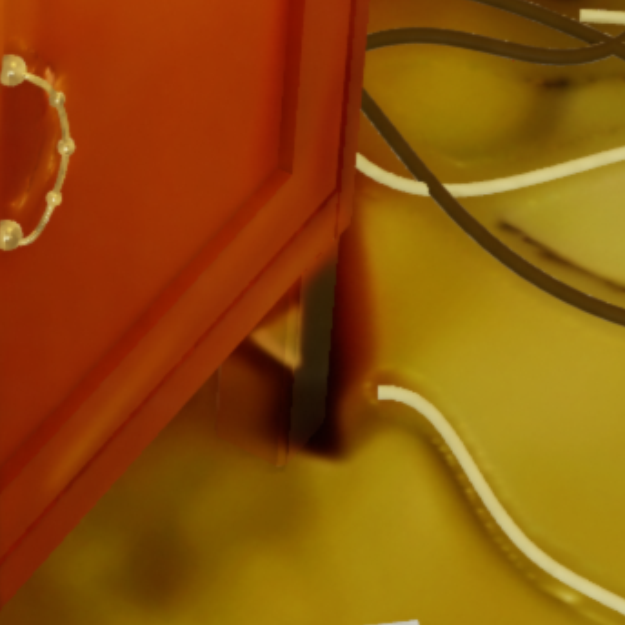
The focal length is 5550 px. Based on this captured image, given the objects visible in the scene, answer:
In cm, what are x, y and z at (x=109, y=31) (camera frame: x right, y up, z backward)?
(-9.1, 12.5, -248.0)

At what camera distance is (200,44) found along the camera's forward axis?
2580mm

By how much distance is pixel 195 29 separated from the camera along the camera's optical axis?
2.566 metres

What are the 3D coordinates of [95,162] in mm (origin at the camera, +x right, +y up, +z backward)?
(-99, 68, -2528)

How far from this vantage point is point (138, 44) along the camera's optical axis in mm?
2515

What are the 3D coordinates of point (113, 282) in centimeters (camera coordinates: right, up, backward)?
(-9.4, 1.4, -260.9)

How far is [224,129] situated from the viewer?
8.696ft

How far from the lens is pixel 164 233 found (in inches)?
103.90

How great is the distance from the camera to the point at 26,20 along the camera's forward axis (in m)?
2.395

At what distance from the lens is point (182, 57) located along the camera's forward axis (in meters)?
2.567

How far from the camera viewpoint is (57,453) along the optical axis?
2618mm

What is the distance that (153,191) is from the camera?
260.5 cm
